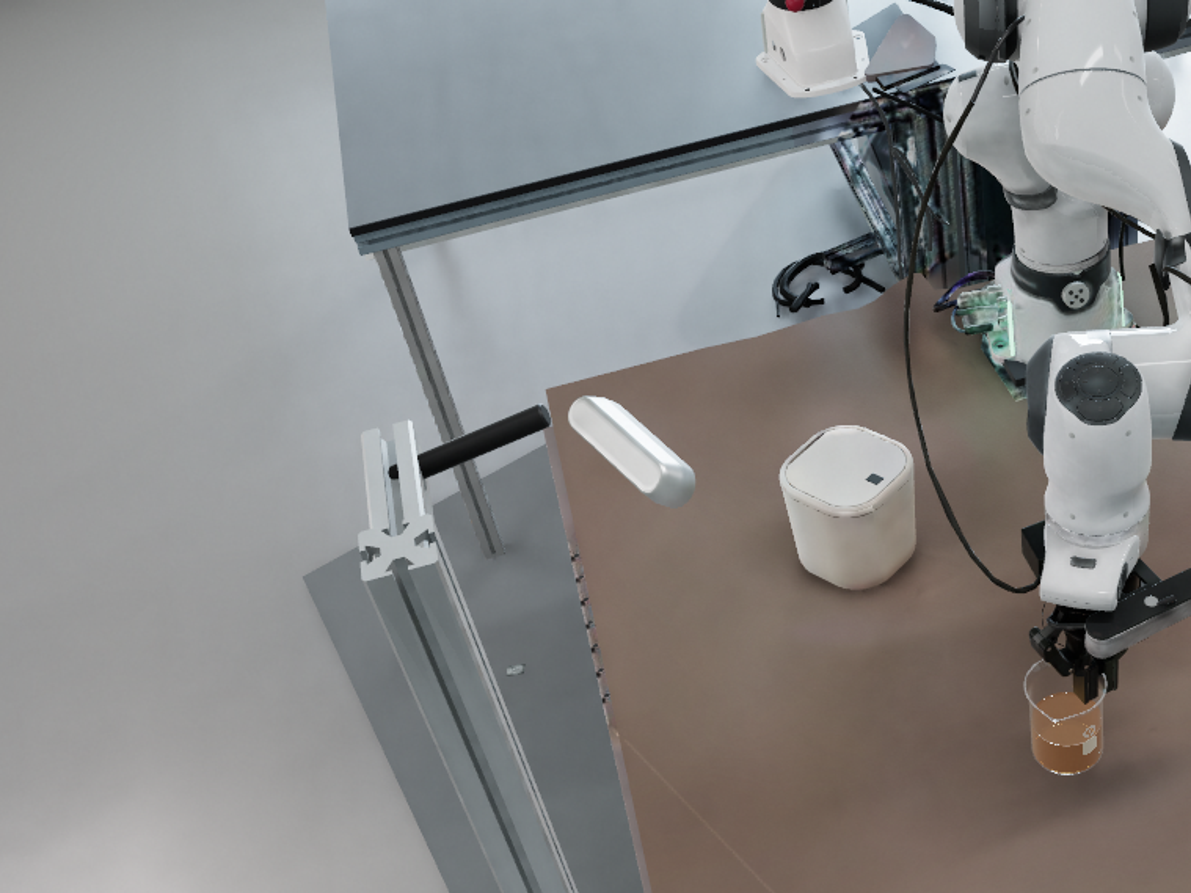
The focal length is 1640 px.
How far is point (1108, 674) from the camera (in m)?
1.547
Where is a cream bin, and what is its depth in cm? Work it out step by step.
Location: (844, 512)
Endpoints: (845, 425), (850, 589)
Span in the image = sqrt((850 - 845)**2 + (589 - 425)**2) = 164 px
Physical span ~ 18.4 cm
Depth = focal length * physical span / span in the image = 1640 * 18.4 / 164 = 184.0 cm
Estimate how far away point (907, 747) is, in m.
1.672
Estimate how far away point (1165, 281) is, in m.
1.429
